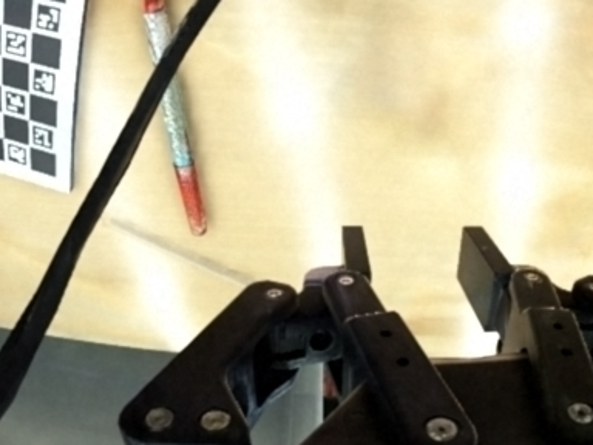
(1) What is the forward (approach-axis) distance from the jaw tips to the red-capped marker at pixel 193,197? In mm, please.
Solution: 118mm
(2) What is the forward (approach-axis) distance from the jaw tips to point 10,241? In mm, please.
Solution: 152mm
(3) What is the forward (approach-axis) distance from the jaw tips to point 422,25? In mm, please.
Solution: 92mm
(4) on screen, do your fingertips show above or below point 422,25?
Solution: below
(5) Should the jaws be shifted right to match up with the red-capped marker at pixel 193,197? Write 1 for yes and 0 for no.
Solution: 0
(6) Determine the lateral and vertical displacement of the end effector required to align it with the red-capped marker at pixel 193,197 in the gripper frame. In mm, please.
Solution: 109mm left / 22mm down
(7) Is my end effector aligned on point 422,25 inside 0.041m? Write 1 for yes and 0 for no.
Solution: 0
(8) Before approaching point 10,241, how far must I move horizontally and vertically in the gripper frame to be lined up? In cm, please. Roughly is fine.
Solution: 28cm left / 7cm down
